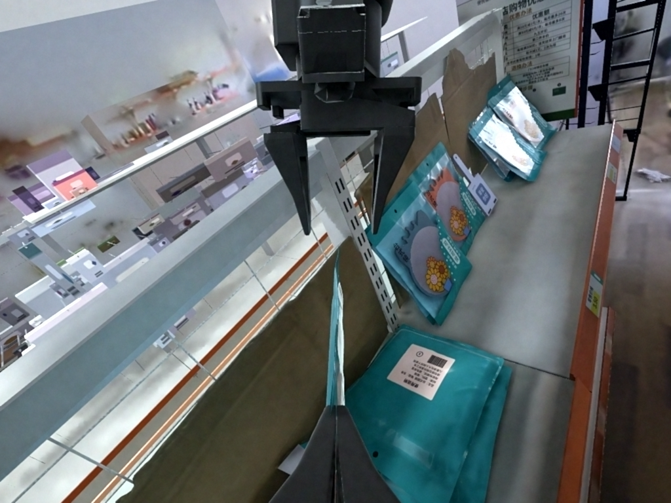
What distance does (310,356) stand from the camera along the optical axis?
427 millimetres

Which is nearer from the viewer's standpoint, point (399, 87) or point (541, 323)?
point (399, 87)

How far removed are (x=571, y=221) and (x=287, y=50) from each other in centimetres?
71.8

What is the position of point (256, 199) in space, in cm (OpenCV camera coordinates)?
(-8.7, -5.8, 33.3)

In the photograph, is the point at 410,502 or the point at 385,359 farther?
the point at 385,359

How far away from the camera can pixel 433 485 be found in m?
0.34

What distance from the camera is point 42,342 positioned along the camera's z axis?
258mm

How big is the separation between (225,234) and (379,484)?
0.929ft

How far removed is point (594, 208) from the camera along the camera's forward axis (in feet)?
2.16

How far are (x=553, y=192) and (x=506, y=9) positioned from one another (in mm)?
599

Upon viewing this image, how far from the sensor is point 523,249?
0.64 meters

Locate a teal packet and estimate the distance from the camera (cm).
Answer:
(335,395), 12.2 cm

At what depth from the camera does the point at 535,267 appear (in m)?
0.59

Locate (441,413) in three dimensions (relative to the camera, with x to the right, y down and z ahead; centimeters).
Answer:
(13.6, 20.7, 38.4)

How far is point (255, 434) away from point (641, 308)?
177.0 centimetres

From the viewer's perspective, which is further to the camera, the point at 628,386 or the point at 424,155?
the point at 628,386

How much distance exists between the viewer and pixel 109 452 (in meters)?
1.33

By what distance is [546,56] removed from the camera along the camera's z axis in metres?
0.92
